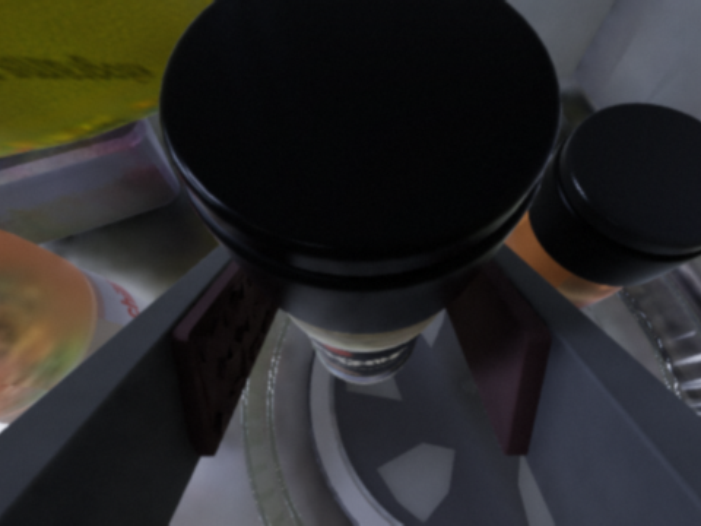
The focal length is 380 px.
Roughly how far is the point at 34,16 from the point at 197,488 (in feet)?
0.608

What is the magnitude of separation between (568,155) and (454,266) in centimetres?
6.9

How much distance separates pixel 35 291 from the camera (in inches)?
4.29

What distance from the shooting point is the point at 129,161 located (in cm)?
19.0

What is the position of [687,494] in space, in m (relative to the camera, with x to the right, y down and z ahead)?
(0.022, 0.015, 0.024)

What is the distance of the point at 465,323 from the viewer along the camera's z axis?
6.9 cm

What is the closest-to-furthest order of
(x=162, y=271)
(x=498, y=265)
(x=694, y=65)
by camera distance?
(x=498, y=265) < (x=694, y=65) < (x=162, y=271)

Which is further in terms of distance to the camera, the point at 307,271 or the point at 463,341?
the point at 463,341

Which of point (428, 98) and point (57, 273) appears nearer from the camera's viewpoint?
point (428, 98)

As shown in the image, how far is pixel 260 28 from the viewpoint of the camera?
40 mm

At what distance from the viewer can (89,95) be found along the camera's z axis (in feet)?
0.485

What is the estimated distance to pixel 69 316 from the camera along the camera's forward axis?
11.9 centimetres

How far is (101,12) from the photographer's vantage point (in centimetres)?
12.4

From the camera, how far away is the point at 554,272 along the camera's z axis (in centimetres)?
10.6

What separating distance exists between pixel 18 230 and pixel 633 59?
318 mm

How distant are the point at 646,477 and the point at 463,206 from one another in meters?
0.025

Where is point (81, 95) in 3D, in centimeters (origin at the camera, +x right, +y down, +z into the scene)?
(-9.9, -6.2, 14.6)
